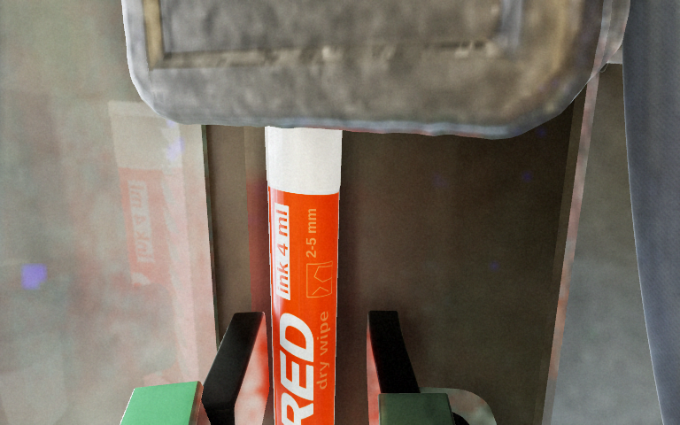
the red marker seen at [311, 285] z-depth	11 cm.
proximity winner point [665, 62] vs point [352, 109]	Point [352, 109].
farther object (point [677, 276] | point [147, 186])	Point [677, 276].
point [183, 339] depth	12 cm.
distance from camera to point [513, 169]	10 cm.
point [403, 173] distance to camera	12 cm.
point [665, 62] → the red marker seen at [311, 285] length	20 cm.
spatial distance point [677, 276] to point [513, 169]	18 cm.
